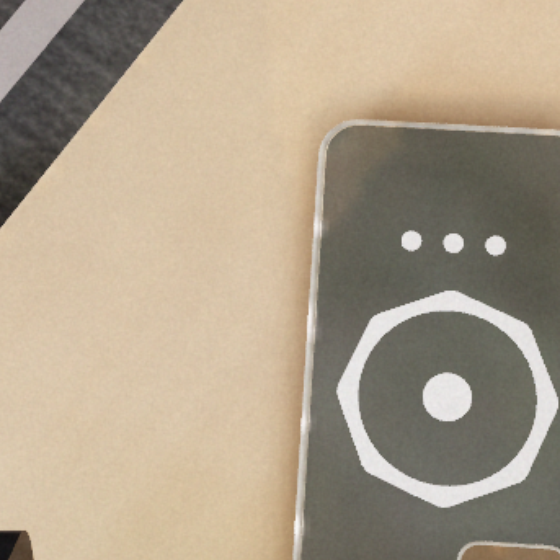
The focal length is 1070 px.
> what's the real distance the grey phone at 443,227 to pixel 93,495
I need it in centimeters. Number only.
11.6
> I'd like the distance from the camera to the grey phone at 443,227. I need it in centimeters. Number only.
28.3
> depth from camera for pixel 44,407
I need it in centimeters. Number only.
28.8
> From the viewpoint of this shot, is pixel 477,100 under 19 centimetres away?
nope
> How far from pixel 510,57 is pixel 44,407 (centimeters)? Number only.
16.1
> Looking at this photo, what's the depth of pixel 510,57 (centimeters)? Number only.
30.5
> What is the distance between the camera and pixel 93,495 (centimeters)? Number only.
28.2
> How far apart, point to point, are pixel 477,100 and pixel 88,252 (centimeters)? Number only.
11.6
